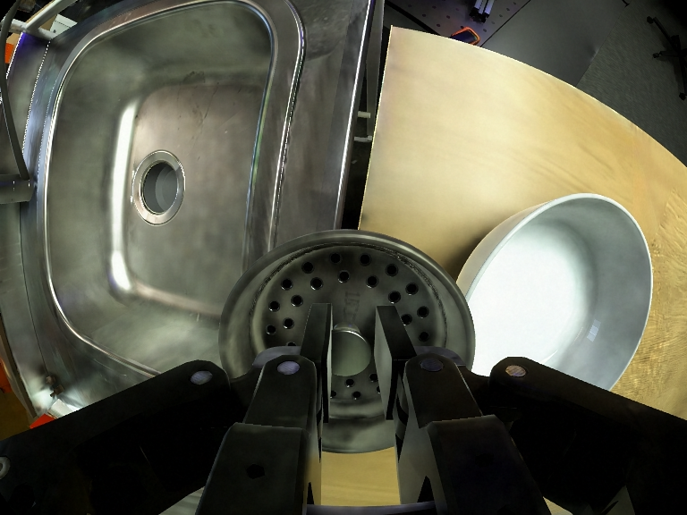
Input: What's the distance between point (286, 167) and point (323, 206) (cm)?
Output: 4.2
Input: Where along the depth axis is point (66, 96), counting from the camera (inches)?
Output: 8.6
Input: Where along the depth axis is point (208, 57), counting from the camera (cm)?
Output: 30.2
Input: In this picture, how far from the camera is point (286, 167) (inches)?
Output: 8.2
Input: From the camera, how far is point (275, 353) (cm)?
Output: 7.0
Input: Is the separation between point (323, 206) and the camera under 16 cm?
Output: No
